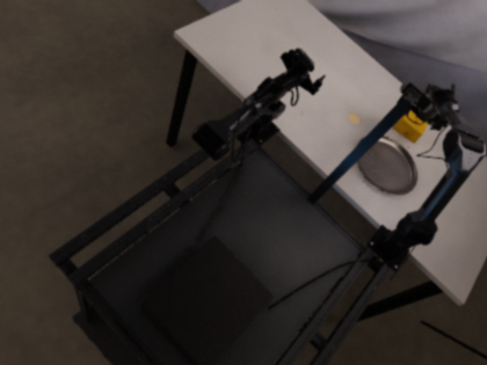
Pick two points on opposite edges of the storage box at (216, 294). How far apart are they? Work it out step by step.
Physical size ≈ 26.5 cm
Endpoints: (169, 340), (245, 267)
Size in pixels = √((245 - 169)² + (340 - 267)²) = 105 px
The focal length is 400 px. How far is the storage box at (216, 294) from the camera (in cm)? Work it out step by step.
Distance from the camera = focal length × physical size / size in pixels = 400 × 26.5 / 105 = 101.0 cm
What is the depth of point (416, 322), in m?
2.09
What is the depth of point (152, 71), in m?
2.35
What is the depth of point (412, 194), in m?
1.48
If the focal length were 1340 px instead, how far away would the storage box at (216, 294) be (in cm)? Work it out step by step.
Distance from the camera = focal length × physical size / size in pixels = 1340 × 26.5 / 105 = 338.2 cm
